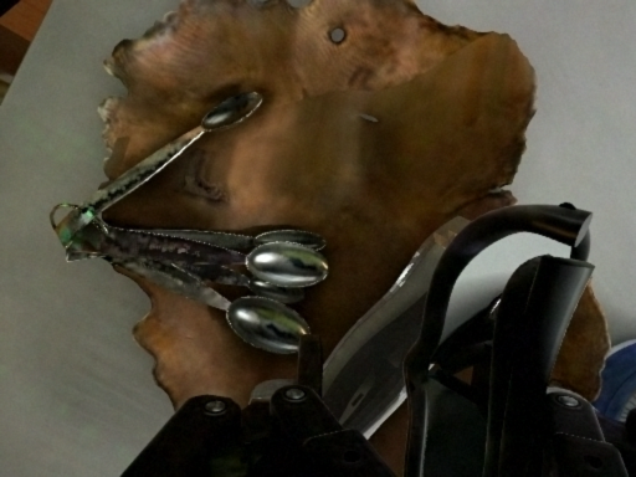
The 3D distance between point (590, 467) and point (288, 218) comes to 209 mm.
The metal measuring spoons @ (287, 272) sits 280 mm from the camera.
The 3D distance between the metal measuring spoons @ (287, 272) and point (391, 283) comes to 62 mm.
The estimated distance from point (635, 312) to point (257, 435) is 281 mm.
Subtracting the depth of point (590, 467) from that of point (180, 117) gives 176 mm.
In the real scene, point (44, 431) and point (180, 117) are separated by 214 mm, point to point.
The camera's distance to point (391, 283) comes out to 287 mm.
